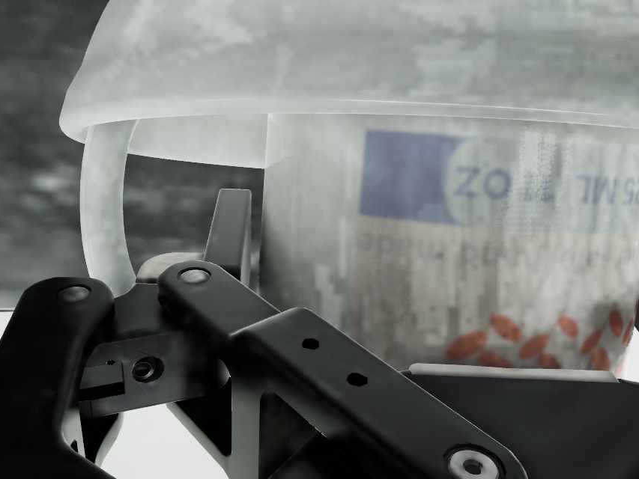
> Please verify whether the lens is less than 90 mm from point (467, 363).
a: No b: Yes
a
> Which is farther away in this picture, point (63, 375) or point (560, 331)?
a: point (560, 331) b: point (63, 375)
a
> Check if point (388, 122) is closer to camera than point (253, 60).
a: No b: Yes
a
